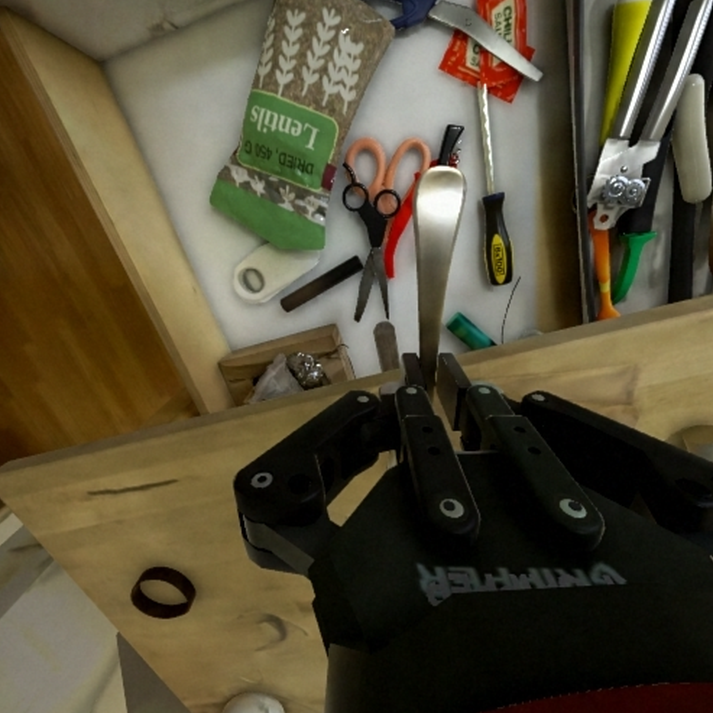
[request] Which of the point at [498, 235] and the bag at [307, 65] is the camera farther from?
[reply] The point at [498, 235]
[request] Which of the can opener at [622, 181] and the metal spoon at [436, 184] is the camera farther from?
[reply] The can opener
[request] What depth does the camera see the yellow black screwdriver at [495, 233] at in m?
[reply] 0.35 metres
